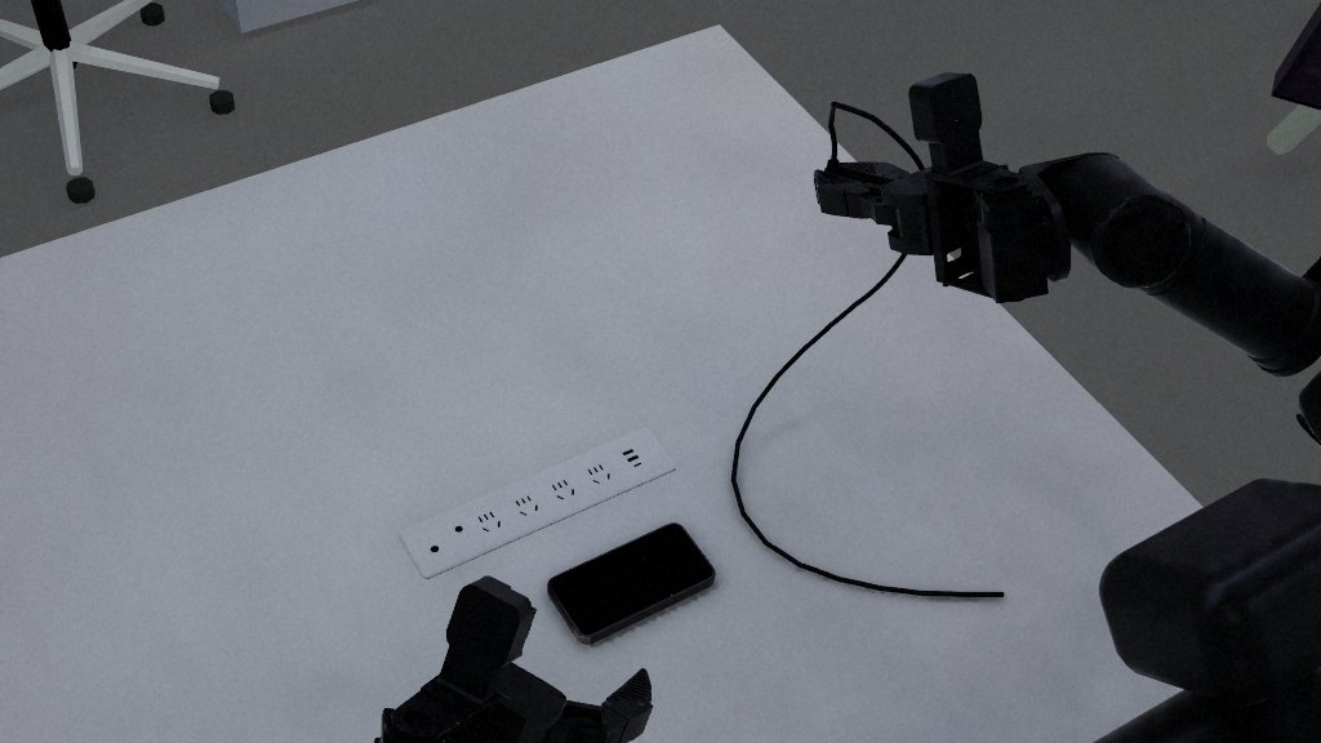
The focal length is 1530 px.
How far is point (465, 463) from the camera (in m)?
1.581
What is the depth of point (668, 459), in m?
1.594
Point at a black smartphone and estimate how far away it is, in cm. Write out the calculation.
Location: (653, 582)
Edge pixels: (561, 615), (699, 549)
Apparent span = sqrt((699 - 561)^2 + (615 - 549)^2) = 153 px
Actual span: about 15.4 cm
Distance from the camera = focal length * actual span / apparent span = 1530 * 15.4 / 153 = 154.0 cm
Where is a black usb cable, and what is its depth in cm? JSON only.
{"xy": [854, 305], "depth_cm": 152.3}
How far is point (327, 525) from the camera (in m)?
1.520
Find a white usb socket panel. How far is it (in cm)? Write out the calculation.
Location: (570, 492)
Edge pixels: (410, 556), (660, 446)
Apparent span = sqrt((660 - 410)^2 + (556 - 446)^2) = 273 px
Actual span: about 28.5 cm
Distance from the camera = focal length * actual span / apparent span = 1530 * 28.5 / 273 = 159.7 cm
